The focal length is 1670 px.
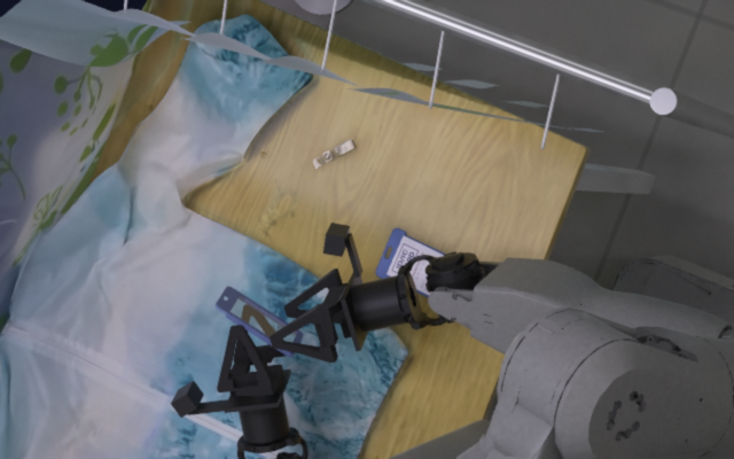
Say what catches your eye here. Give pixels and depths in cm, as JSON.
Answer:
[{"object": "blue card case", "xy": [235, 309], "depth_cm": 197.5}, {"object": "blue badge cover", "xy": [380, 273], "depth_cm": 210.5}]

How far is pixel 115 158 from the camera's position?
223.3 cm

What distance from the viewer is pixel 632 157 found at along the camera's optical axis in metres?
2.743

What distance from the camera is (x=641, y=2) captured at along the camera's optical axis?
8.973 feet

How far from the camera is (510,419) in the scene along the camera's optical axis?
1.413 m

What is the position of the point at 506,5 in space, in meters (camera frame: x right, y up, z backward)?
(0.235, 0.378, -2.812)

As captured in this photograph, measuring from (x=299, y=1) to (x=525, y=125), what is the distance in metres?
0.973

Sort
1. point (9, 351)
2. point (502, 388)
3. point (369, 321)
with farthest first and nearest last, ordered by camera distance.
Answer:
point (9, 351), point (369, 321), point (502, 388)

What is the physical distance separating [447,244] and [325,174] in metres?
0.186

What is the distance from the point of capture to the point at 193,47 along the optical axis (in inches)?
85.12

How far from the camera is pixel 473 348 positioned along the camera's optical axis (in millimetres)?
2069

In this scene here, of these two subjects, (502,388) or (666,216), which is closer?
(502,388)

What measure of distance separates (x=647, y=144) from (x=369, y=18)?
0.532 metres

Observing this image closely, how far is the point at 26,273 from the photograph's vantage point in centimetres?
218.5

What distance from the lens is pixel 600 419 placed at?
54.19 inches

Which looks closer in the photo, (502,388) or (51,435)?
(502,388)

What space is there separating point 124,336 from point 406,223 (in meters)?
0.423

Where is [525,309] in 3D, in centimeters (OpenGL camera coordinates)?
(17.5, -8.8, -183.8)
